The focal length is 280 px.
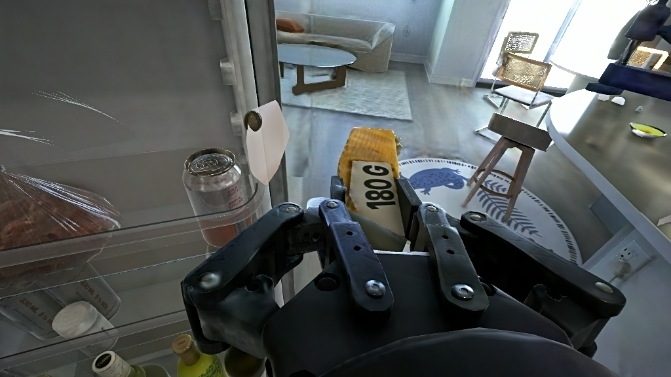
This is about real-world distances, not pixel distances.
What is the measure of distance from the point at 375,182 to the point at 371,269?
89mm

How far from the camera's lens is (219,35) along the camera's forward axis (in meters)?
0.302

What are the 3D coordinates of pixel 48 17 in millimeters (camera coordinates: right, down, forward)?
(-263, -156, 256)

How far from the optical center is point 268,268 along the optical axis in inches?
4.21

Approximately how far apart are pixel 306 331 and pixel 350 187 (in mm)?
99

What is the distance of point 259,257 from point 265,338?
1.24 inches

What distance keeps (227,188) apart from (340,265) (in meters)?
0.254

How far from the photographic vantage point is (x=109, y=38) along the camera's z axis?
0.279 meters

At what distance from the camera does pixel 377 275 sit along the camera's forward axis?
0.272 feet

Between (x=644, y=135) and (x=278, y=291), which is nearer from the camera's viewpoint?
(x=278, y=291)

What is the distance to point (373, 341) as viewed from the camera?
71 mm

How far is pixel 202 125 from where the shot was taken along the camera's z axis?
36.3cm

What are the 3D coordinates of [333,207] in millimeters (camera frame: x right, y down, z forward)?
(-1, 8, 127)

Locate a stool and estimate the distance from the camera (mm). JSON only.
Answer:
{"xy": [522, 138], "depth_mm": 1646}

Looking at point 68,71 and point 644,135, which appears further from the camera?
point 644,135

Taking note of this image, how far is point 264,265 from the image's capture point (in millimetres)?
104

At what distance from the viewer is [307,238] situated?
0.412 ft

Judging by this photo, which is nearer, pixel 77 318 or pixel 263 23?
pixel 263 23
